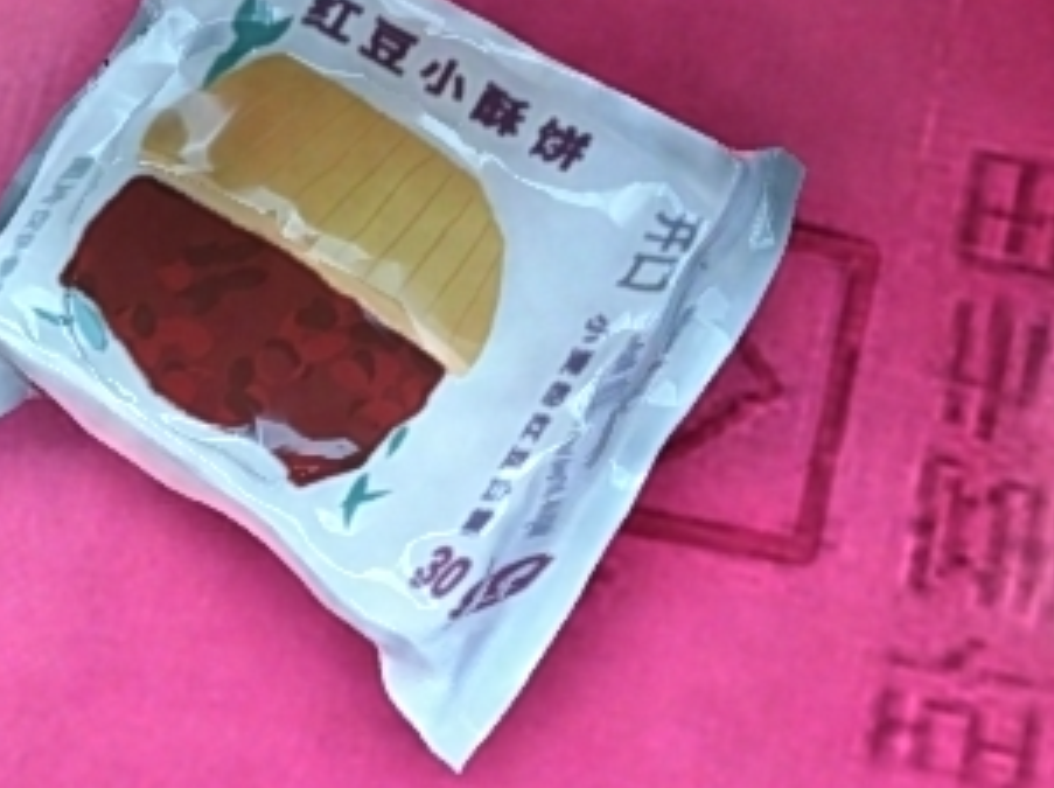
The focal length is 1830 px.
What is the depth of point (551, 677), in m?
0.27
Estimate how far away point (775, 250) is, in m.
0.26
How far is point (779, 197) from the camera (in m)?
0.26
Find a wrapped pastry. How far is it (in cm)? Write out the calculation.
Position in the image: (442, 404)
Opposite edges: (58, 112), (647, 475)
Apparent size = √((647 - 58)² + (475 - 112)²) = 692 px
True size ≈ 9.7 cm
Distance = focal length × true size / apparent size = 1830 × 9.7 / 692 = 25.7 cm
